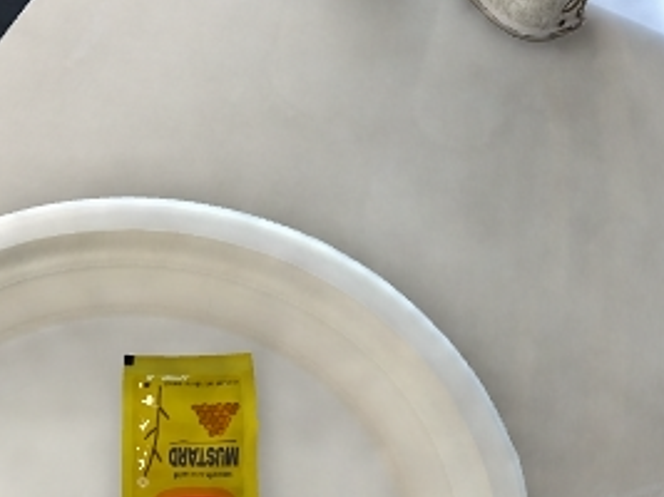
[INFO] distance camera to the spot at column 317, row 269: 0.17 m
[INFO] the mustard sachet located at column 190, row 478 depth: 0.15 m
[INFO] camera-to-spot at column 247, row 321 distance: 0.18 m
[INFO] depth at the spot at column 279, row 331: 0.18 m
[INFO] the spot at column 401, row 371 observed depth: 0.17 m
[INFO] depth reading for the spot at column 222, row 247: 0.17 m
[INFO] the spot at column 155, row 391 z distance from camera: 0.16 m
